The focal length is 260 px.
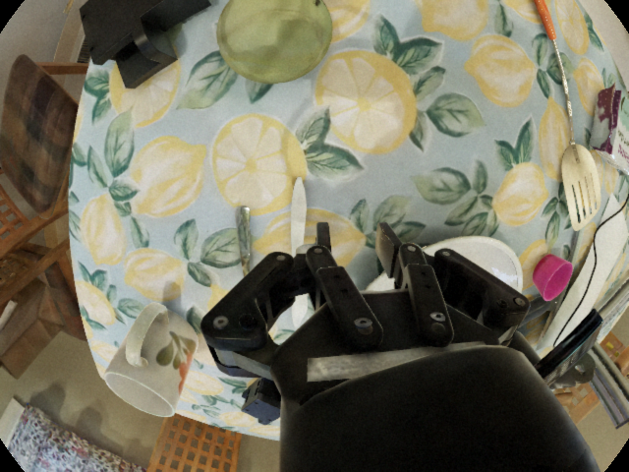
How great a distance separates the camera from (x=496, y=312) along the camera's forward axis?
8.2cm

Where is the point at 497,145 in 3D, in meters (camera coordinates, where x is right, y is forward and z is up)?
(0.163, 0.179, 0.081)

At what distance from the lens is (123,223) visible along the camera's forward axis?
7.94 inches

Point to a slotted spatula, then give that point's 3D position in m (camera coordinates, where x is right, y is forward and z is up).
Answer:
(572, 156), at (0.286, 0.173, 0.088)

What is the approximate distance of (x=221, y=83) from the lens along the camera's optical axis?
0.156m

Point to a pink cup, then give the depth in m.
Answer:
[552, 284], 0.237 m

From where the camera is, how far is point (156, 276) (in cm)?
23.0

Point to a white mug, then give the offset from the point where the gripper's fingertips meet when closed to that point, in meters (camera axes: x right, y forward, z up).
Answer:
(155,375), offset (-0.170, 0.006, -0.129)

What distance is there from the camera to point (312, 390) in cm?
5.8

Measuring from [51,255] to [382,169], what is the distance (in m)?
1.107

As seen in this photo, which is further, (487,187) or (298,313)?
(298,313)

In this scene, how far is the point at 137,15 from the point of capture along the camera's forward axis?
0.091 meters

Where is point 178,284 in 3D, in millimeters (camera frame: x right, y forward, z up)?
(-139, 235, -50)

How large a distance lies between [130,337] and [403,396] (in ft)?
0.741

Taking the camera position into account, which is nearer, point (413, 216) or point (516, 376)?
point (516, 376)

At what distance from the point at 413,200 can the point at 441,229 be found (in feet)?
0.143

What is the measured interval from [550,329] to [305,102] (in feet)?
1.590

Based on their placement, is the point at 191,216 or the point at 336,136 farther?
the point at 191,216

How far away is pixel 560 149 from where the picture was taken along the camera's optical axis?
176 mm

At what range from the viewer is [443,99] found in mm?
165
